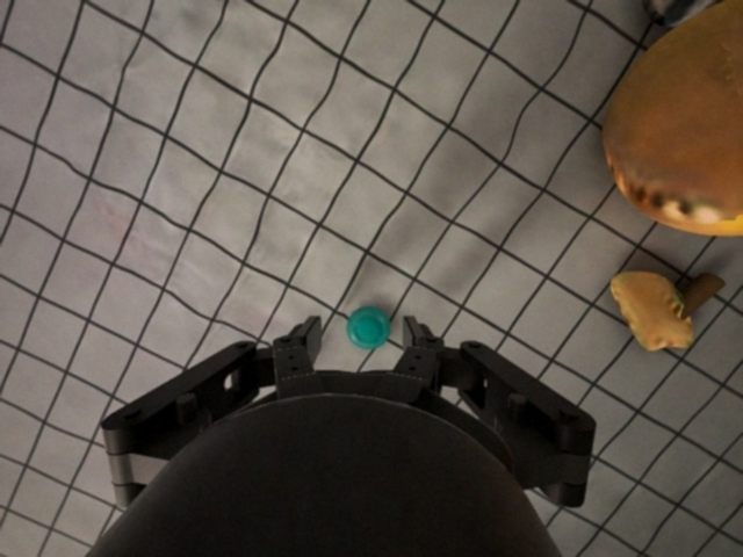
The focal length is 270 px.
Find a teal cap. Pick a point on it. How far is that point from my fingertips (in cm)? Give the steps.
Where the fingertips would meet: pixel (361, 333), depth ≈ 17.1 cm
Teal cap: pixel (368, 319), depth ≈ 18.2 cm
Forward = object depth − fingertip depth = 18.2 − 17.1 = 1.1 cm
Right of the fingertips ≈ 0.4 cm
Down from the fingertips ≈ -0.6 cm
Straight-line distance = √(forward² + right² + down²) = √(1.1² + 0.4² + (-0.6)²) = 1.3 cm
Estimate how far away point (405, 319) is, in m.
0.161
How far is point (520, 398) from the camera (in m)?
0.083
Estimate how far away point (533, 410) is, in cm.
8.1
